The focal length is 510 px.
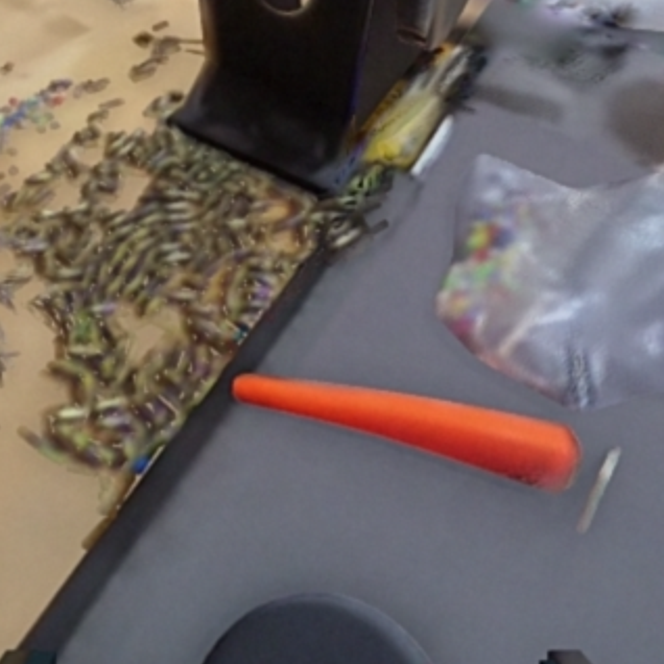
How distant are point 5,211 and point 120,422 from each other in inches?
4.34

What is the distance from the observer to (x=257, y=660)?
0.408 ft

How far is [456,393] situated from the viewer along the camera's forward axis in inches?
6.87

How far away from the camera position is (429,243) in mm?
202

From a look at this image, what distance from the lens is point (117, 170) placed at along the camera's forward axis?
20.7 cm

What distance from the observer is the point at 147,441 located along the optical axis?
0.156 m

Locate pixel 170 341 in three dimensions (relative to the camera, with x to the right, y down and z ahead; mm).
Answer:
(-61, 1, 172)

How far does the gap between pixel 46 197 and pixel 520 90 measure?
0.723ft

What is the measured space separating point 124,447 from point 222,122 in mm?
149

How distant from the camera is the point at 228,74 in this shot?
8.51 inches

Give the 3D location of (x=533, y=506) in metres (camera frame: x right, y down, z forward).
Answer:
(0.051, 0.046, 0.161)

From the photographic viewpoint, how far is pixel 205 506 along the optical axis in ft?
0.492

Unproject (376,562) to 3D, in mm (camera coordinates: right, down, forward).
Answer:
(7, 60, 150)

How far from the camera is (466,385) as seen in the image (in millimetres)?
176

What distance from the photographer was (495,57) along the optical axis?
10.17 inches
